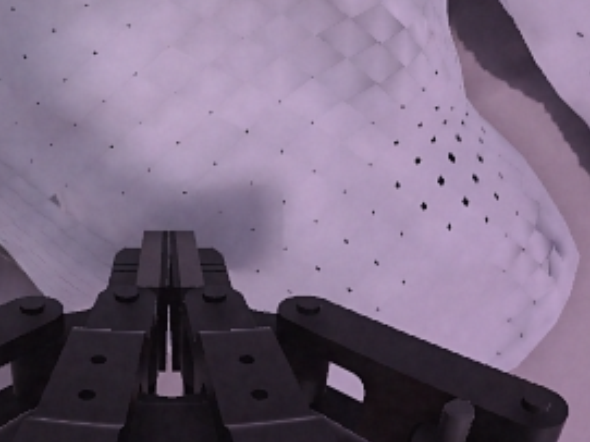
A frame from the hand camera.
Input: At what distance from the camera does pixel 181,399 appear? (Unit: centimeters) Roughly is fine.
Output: 9 centimeters
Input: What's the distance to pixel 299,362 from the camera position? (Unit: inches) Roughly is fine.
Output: 4 inches
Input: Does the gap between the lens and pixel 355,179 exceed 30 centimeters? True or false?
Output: false
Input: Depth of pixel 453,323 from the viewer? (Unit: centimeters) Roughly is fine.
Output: 19 centimeters
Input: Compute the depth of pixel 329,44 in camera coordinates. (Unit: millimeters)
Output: 150 millimeters
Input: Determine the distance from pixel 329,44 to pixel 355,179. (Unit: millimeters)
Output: 39 millimeters
